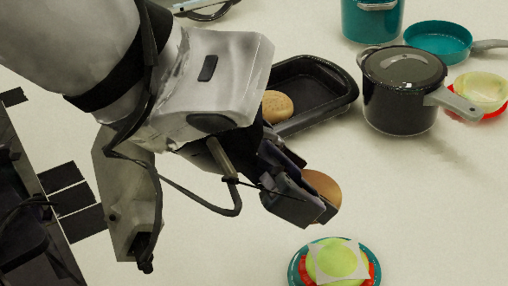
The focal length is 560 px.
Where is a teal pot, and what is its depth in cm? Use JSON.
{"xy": [360, 15], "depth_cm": 93.9}
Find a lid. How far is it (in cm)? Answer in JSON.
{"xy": [392, 62], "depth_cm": 74.8}
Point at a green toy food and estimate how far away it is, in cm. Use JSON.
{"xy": [331, 261], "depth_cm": 58.3}
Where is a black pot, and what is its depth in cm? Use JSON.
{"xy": [386, 108], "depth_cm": 75.1}
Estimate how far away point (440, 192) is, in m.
0.70
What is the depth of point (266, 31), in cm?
102.6
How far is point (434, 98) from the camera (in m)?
0.73
